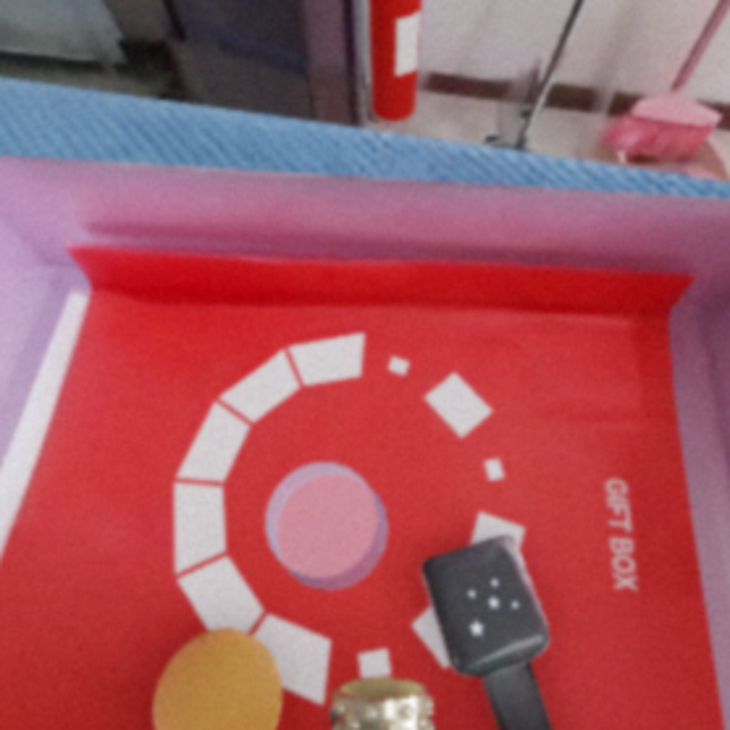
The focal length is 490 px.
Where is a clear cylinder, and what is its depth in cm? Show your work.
Location: (319, 518)
Opposite edges: (281, 480), (370, 569)
Size in the image = √((370 − 281)² + (569 − 480)²) = 126 px
Physical size ≈ 4.3 cm
Depth = focal length × physical size / size in the image = 490 × 4.3 / 126 = 16.7 cm
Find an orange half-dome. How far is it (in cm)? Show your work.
Location: (195, 712)
Opposite edges: (154, 703), (280, 703)
Size in the image = 280 − 154 = 126 px
Physical size ≈ 3.9 cm
Depth = focal length × physical size / size in the image = 490 × 3.9 / 126 = 15.2 cm
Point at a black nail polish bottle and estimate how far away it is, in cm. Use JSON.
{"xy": [500, 647], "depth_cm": 15.6}
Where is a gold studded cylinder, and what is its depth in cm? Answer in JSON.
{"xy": [400, 728], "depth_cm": 11.0}
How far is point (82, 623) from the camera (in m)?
0.18
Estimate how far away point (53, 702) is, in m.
0.17
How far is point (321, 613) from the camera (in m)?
0.18
